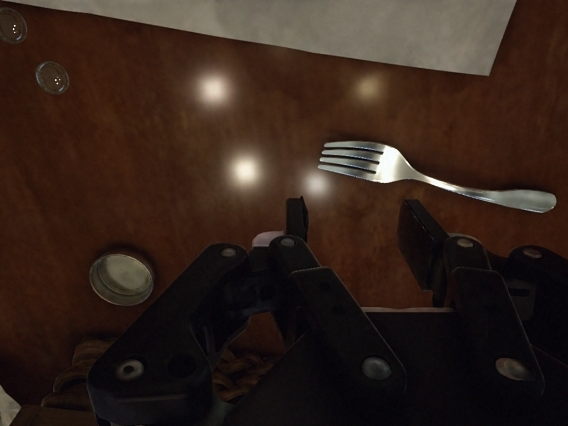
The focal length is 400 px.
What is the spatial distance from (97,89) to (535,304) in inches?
9.43

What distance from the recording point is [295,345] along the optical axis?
0.295ft

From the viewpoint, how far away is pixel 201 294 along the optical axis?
100 millimetres

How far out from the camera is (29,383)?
13.05 inches

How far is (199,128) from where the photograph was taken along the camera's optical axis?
0.798 feet

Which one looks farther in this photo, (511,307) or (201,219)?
(201,219)

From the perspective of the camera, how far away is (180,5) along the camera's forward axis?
0.212 m

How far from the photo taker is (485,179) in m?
0.262

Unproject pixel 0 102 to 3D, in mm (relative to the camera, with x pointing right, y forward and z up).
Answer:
(-167, 234, 65)

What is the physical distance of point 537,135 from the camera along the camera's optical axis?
0.818 ft

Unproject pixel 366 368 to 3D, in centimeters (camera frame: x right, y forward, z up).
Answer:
(1.5, 7.4, -2.9)

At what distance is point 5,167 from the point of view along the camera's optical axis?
0.251 meters

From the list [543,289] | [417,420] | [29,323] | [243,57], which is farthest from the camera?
[29,323]

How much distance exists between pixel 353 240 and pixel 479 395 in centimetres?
20.5

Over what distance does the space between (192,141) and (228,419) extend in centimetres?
19.7

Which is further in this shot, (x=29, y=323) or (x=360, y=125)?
(x=29, y=323)
